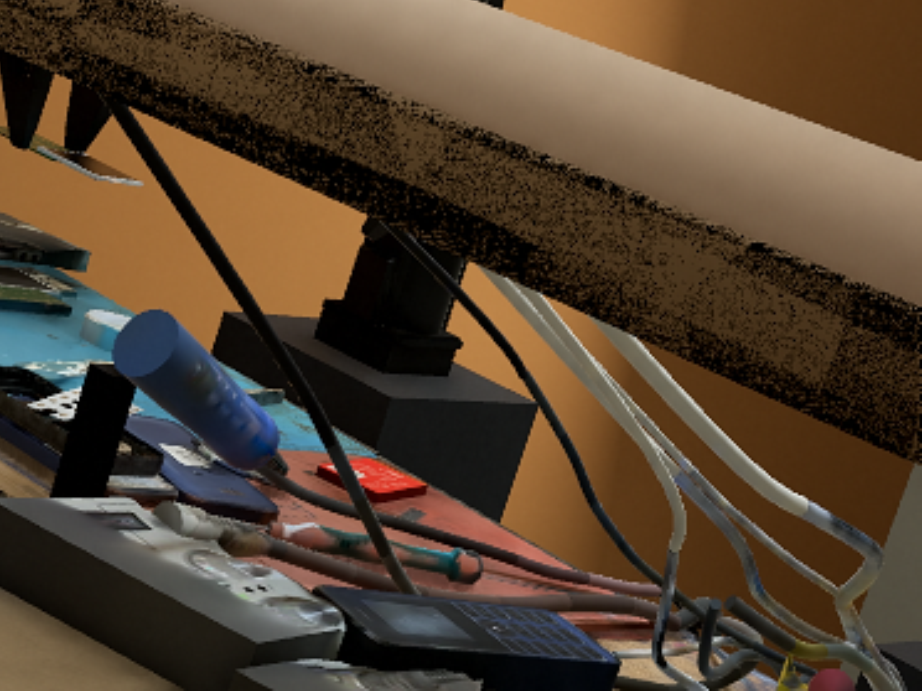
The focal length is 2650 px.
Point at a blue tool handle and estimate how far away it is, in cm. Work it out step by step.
Location: (229, 407)
Opposite edges: (182, 423), (230, 375)
Span in pixels = √((230 - 182)² + (423 - 375)²) = 68 px
Real span ≈ 2.8 cm
Distance from the camera = focal length × real span / span in pixels = 2650 × 2.8 / 68 = 109.1 cm
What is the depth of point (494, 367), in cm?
264.6
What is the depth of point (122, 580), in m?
0.947
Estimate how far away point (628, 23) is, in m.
2.599
